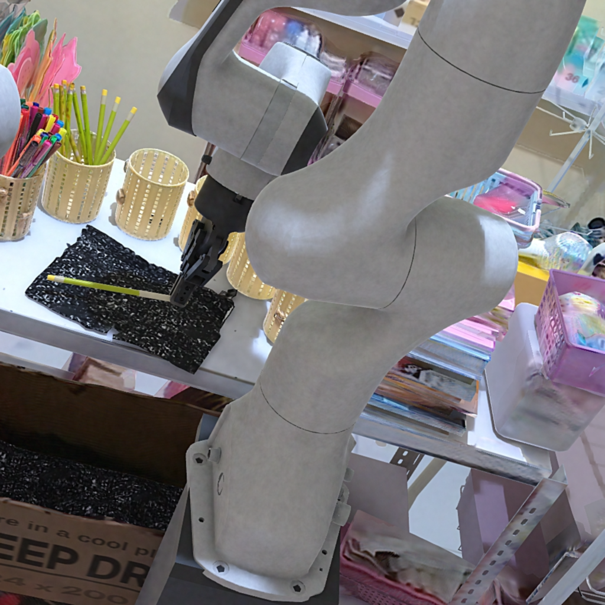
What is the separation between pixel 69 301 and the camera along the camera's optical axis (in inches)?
44.74

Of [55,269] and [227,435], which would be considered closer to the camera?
[227,435]

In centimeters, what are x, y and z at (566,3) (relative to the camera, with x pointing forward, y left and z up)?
(63.5, -18.4, 20.8)

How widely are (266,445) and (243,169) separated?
0.34m

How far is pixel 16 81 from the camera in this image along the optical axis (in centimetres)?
120.4

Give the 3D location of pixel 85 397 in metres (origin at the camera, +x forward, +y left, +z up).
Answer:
(1.386, 0.329, -0.144)

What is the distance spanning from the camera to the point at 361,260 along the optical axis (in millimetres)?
749

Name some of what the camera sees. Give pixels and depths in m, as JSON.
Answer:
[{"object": "empty yellow basket", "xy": [155, 195], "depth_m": 1.234}, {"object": "long thin stick", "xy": [116, 288], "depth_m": 1.142}, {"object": "purple basket", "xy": [566, 371], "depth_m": 1.127}]

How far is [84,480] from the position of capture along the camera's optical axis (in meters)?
1.44

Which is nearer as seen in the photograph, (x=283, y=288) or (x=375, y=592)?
(x=283, y=288)

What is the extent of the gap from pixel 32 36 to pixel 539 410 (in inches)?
32.67

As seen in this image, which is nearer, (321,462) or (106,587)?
(321,462)

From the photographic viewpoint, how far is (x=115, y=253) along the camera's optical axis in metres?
1.23

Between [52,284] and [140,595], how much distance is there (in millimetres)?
455

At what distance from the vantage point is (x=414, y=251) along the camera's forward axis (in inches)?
30.28

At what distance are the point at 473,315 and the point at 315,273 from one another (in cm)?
17.3

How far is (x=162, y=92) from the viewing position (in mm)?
959

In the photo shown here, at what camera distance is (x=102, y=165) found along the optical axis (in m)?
1.21
